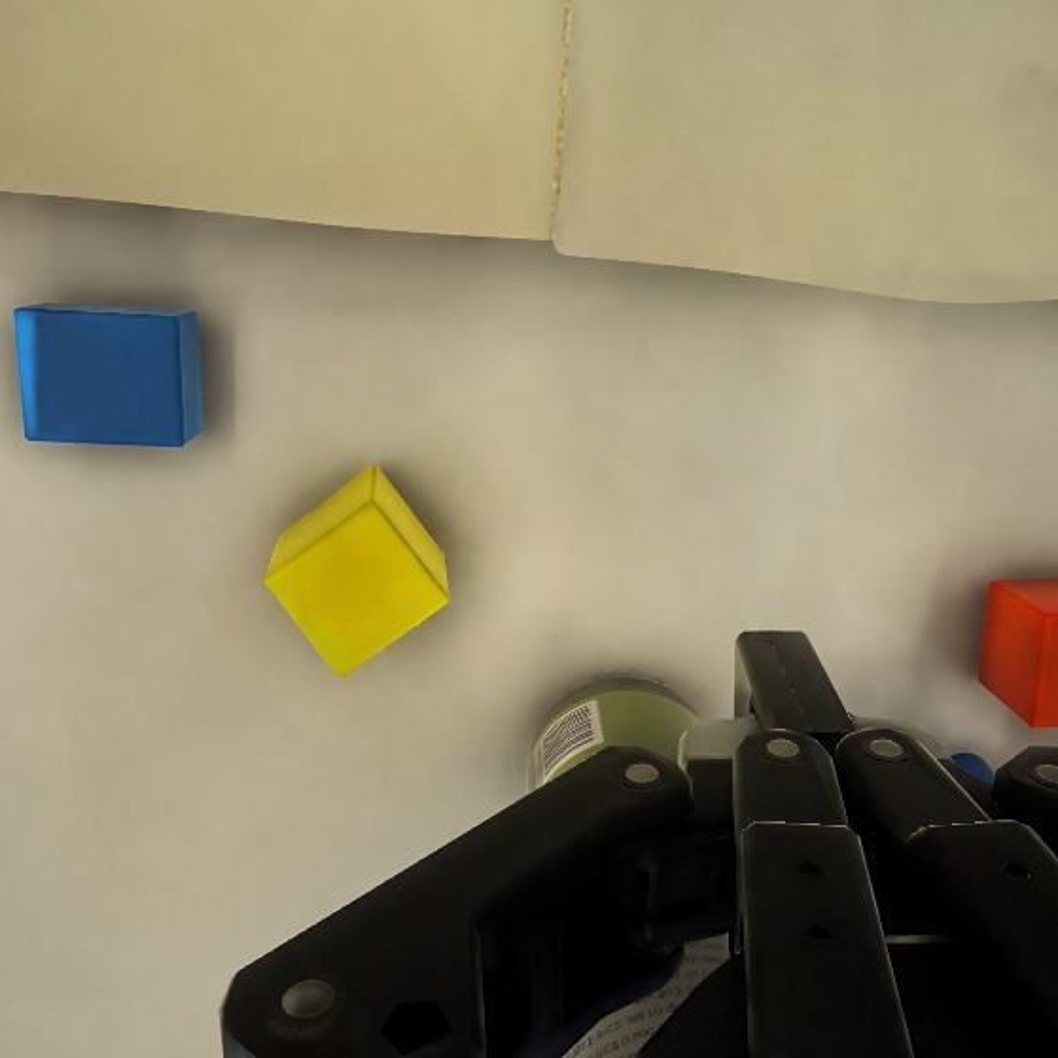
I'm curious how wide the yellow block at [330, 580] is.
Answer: 3.9 cm
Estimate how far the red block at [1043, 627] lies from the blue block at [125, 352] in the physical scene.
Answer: 21.9 cm
